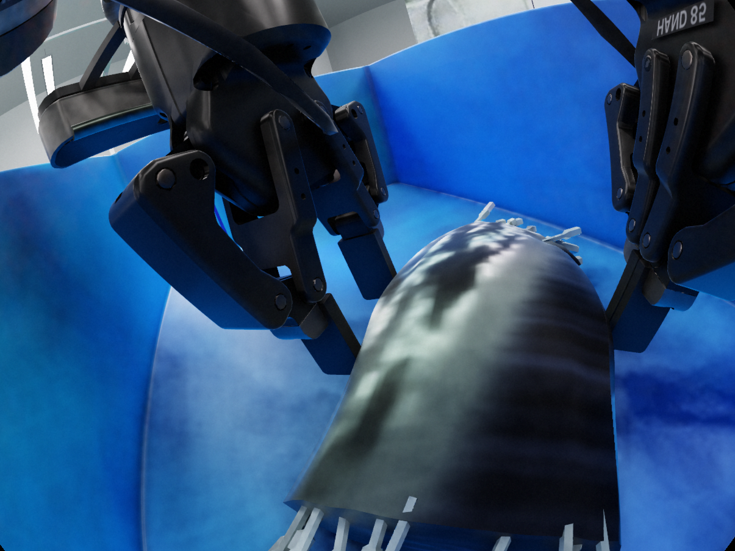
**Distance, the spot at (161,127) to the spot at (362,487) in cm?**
20.1

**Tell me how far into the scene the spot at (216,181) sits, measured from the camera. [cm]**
9.2

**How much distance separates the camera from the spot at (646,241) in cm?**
6.9

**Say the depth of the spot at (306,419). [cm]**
12.8

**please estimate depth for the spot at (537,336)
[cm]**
8.1

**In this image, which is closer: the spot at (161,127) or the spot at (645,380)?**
spot at (645,380)

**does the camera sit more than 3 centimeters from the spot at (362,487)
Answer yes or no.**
Yes

